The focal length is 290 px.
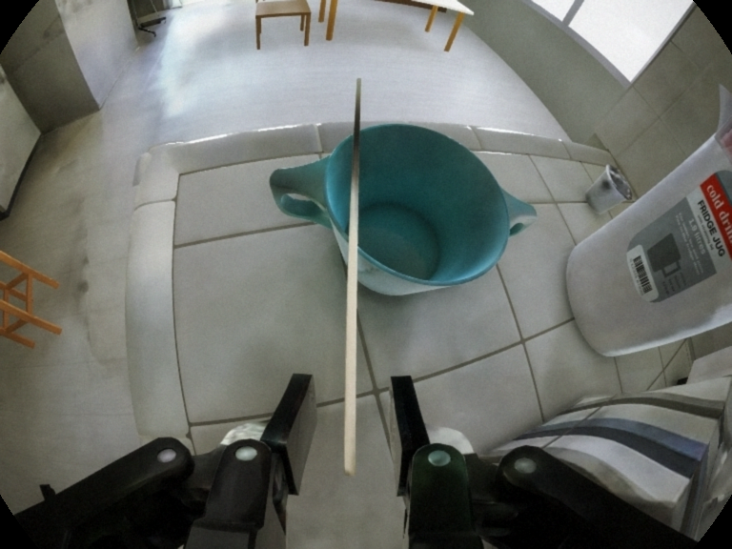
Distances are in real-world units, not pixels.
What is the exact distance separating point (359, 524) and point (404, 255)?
16.7 centimetres

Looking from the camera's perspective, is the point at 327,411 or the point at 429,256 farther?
the point at 429,256

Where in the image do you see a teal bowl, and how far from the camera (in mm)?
(450,201), 177 mm

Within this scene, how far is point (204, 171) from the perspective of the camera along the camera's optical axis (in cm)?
18.9

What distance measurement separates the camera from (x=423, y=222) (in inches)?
7.75

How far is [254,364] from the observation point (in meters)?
0.150

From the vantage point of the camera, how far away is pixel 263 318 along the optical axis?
6.30 inches

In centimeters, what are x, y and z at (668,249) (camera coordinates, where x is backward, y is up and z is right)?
(-11.0, 1.5, 18.4)

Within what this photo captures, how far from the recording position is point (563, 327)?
196 millimetres

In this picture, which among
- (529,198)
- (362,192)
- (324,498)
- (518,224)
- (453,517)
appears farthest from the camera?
(529,198)

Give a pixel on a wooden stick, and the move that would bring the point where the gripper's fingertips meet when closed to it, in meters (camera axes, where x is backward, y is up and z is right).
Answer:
(351,428), offset (0.012, -0.006, 0.000)

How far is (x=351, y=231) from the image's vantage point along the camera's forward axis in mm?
114

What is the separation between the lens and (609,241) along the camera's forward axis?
167 mm

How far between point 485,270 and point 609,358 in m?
0.199

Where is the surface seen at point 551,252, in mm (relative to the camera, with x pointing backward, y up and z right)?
(-221, 20, 162)

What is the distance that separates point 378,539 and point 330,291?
6.15 inches

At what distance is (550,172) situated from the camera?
266 millimetres

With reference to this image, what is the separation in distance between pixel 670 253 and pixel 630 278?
3.7 centimetres

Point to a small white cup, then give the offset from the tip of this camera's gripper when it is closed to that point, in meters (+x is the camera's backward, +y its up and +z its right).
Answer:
[601, 192], offset (-0.139, 0.133, 0.260)

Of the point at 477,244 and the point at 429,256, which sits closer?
the point at 477,244
